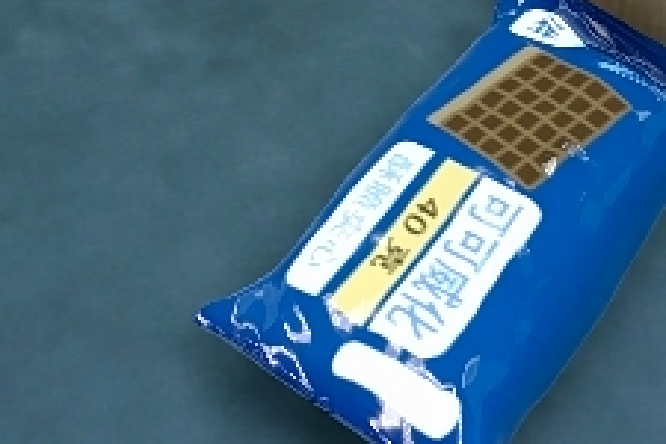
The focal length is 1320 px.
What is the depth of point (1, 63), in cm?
34.7
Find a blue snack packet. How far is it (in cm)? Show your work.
Pixel: (563, 93)
Edge pixels: (378, 143), (606, 305)
Size in the image = sqrt((606 - 378)**2 + (305 - 143)**2) = 280 px
Real size ~ 5.3 cm
Depth = focal length * real size / size in the image = 1320 * 5.3 / 280 = 25.0 cm
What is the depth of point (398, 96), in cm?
31.8
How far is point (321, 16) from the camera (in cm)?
34.6
